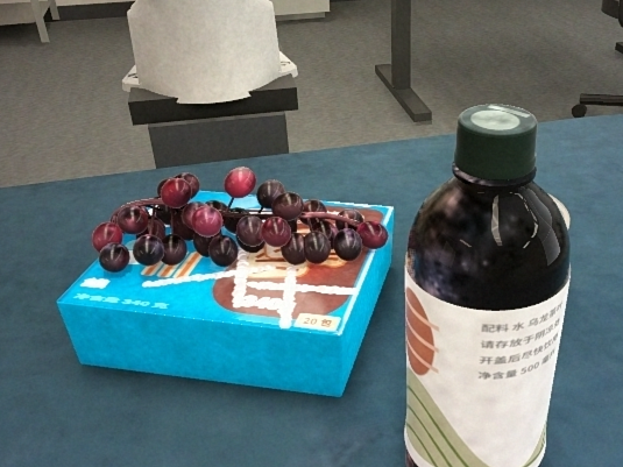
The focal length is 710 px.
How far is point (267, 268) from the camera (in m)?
0.418
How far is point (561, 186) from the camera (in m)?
0.614
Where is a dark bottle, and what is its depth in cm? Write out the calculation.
Location: (482, 315)
Edge pixels: (405, 323), (562, 324)
Span in pixels = sqrt((562 - 405)^2 + (324 - 323)^2) = 157 px
Actual span ≈ 6.4 cm
Distance from the camera = focal length * actual span / span in pixels = 710 * 6.4 / 157 = 28.9 cm
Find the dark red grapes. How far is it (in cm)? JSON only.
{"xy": [132, 220], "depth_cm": 40.7}
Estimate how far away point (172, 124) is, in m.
0.737
